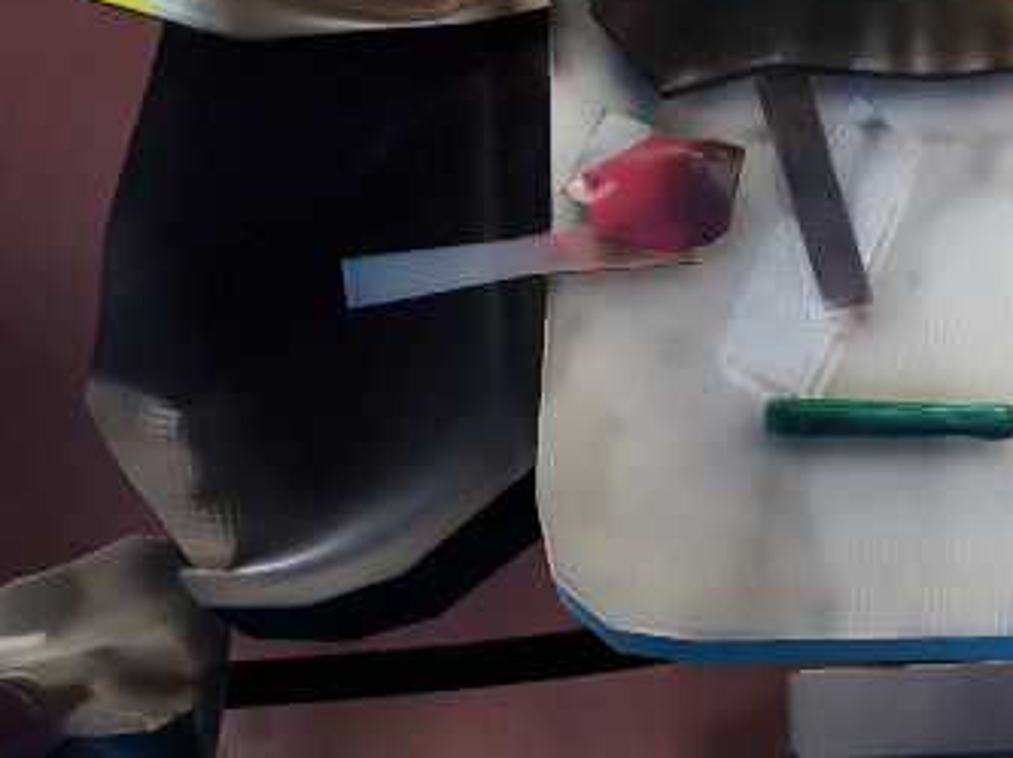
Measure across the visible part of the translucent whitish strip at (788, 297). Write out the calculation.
Physical span ≈ 2.1 cm
Edge pixels: (757, 282), (839, 323)
Span in the image = √((839 − 757)² + (323 − 282)²) = 92 px
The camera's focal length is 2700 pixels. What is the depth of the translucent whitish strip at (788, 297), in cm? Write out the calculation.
Distance = focal length × physical span / span in the image = 2700 × 2.1 / 92 = 61.6 cm
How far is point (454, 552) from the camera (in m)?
0.684
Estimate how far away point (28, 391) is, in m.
1.351
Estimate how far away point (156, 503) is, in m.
0.742
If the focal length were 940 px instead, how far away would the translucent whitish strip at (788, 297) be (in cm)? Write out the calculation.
Distance = focal length × physical span / span in the image = 940 × 2.1 / 92 = 21.5 cm
